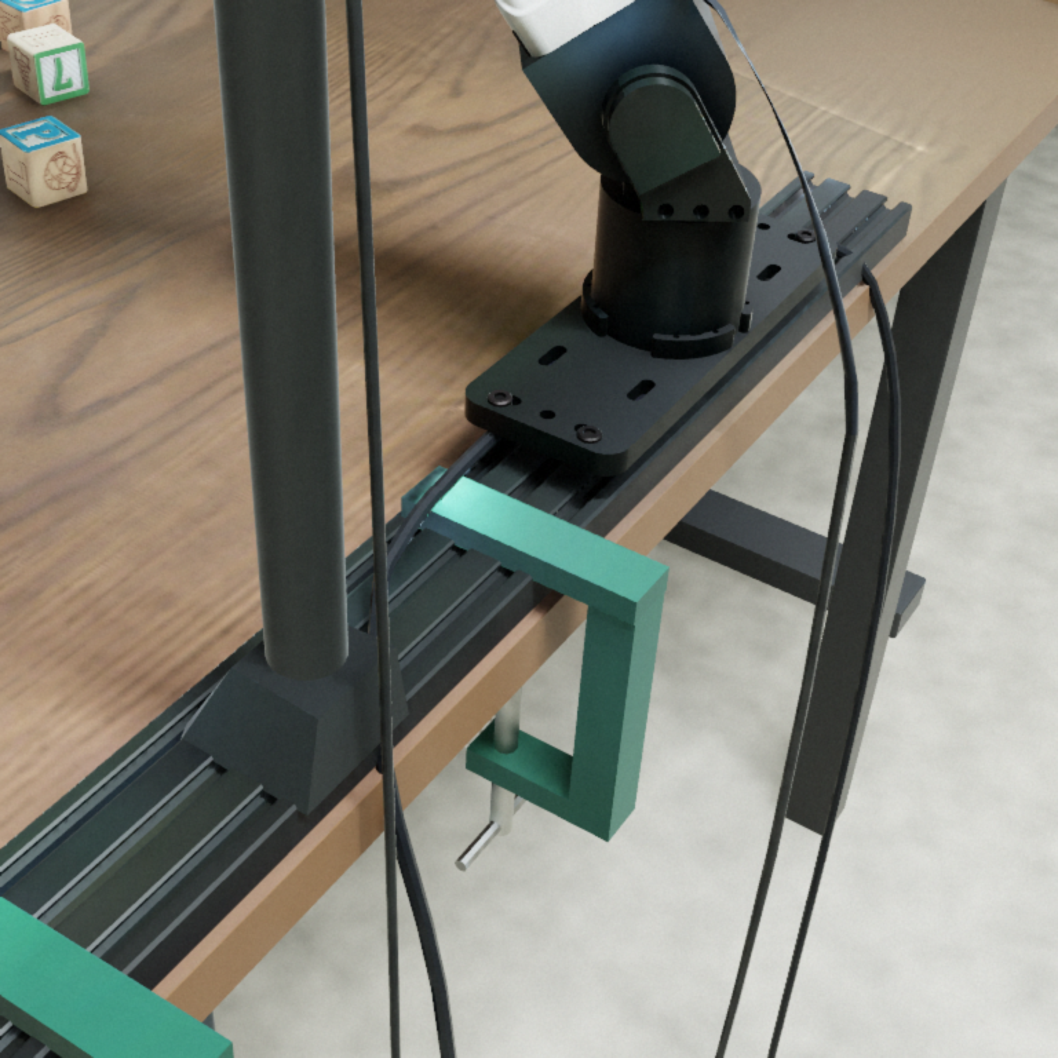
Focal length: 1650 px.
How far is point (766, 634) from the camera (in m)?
1.70
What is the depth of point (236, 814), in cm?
49.1
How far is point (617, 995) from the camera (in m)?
1.35
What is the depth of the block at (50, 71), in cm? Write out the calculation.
True span: about 4.2 cm
Endpoints: (40, 26), (57, 101)
Span in pixels = sqrt((57 - 40)^2 + (101 - 26)^2) = 77 px
Distance from the camera = focal length * true span / span in pixels = 1650 * 4.2 / 77 = 90.0 cm
